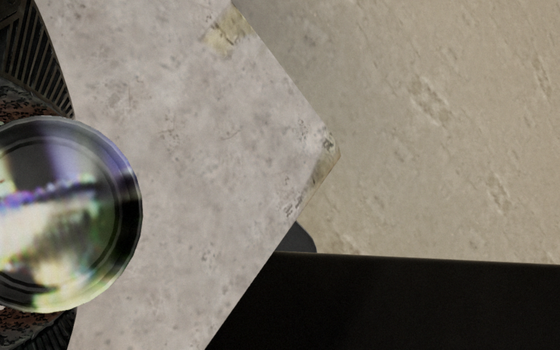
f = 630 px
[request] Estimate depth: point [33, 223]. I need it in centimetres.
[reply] 16.2 cm.
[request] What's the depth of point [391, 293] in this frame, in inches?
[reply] Its depth is about 22.2 in.
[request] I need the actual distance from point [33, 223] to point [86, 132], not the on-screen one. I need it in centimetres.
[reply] Just about 2.8 cm.
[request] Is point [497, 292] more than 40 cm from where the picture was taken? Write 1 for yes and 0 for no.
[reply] 1
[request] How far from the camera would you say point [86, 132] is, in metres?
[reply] Point [86, 132] sits about 0.170 m away.
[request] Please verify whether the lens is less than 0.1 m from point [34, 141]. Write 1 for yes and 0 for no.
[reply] 0
